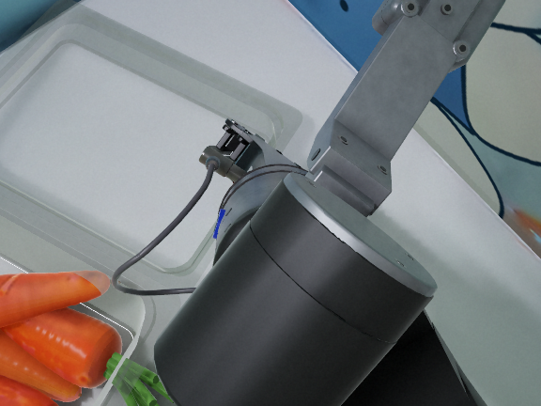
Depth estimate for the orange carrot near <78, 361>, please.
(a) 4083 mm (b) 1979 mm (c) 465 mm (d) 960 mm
(c)
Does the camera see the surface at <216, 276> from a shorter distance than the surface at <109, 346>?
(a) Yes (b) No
(a)
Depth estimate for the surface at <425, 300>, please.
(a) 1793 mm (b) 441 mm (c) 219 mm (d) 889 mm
(c)
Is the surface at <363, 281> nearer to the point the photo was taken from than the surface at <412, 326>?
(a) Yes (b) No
(a)
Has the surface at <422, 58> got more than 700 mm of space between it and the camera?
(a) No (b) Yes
(a)
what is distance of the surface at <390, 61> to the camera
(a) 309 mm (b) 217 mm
(a)
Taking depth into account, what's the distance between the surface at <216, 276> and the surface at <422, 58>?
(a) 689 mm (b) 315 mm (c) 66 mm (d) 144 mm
(d)
